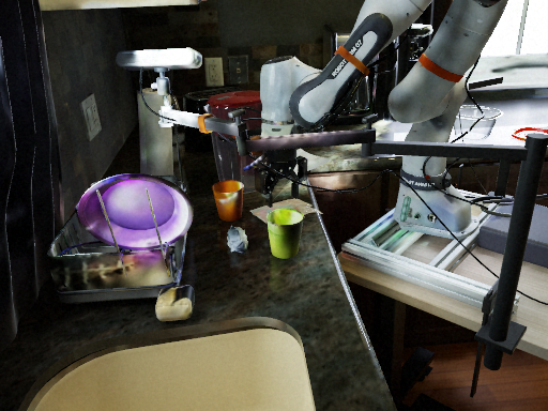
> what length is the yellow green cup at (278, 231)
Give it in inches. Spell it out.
four inches
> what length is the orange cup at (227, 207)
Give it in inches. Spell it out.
four inches
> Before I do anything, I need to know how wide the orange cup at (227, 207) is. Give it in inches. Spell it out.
three inches
